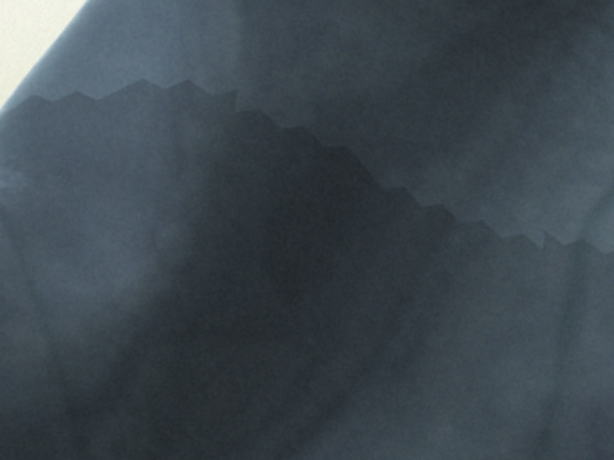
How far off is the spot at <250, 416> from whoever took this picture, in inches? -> 7.2 inches
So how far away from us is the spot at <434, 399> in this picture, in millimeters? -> 192 millimeters
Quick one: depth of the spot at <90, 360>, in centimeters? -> 17.8 centimeters
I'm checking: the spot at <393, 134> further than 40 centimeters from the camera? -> no
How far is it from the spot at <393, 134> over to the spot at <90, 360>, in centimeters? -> 5.7 centimeters
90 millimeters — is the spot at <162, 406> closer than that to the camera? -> no
